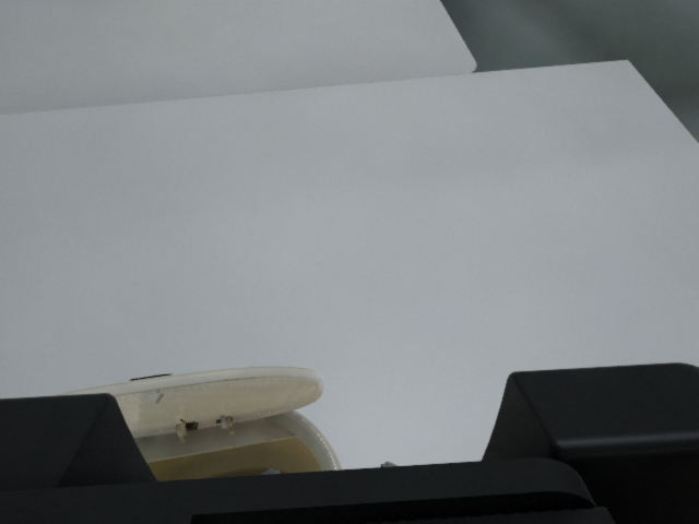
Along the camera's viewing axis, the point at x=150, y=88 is 633mm out.
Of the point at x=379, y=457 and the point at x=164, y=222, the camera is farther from the point at x=164, y=222.
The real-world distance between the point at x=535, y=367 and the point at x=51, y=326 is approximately 402mm.
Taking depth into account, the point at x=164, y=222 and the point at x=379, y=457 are 295mm apart.
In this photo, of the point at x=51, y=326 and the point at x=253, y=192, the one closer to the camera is the point at x=51, y=326.
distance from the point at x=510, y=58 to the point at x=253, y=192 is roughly 956mm
